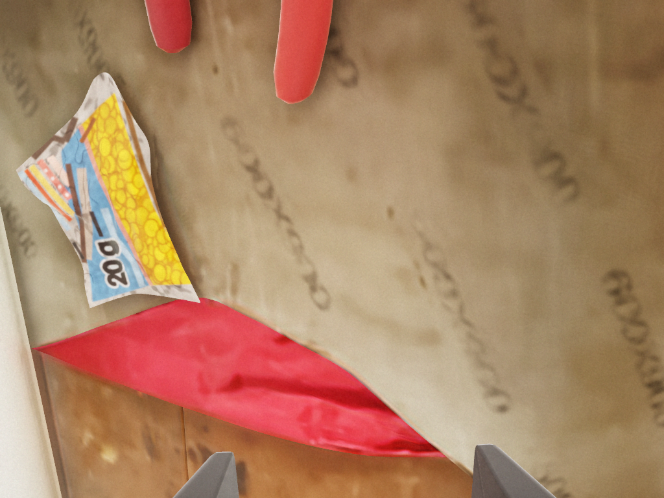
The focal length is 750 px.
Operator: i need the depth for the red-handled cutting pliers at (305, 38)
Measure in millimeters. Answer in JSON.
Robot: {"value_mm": 209}
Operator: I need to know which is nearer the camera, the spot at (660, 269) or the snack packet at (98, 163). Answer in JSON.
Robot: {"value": "spot at (660, 269)"}
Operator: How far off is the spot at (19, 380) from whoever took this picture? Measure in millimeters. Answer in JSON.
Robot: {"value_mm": 366}
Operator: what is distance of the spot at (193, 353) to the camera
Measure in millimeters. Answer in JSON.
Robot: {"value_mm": 326}
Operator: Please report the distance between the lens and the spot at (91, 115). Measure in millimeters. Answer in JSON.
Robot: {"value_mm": 288}
